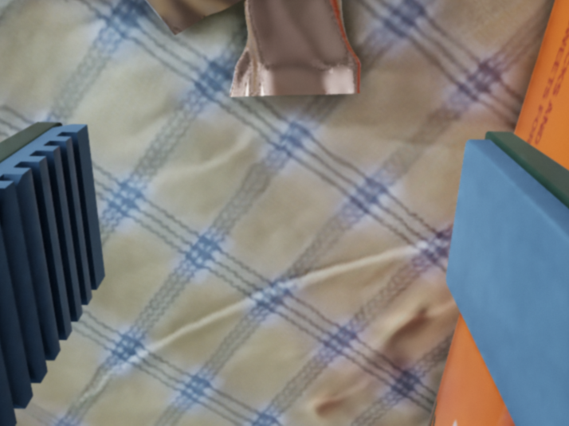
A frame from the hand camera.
In this image, is the spot at pixel (256, 79) less than 6 inches from the tips of the fingers? True or false?
true
In this image, how far are the gripper's fingertips from the spot at pixel (272, 21)?
About 3.2 inches from the spot at pixel (272, 21).
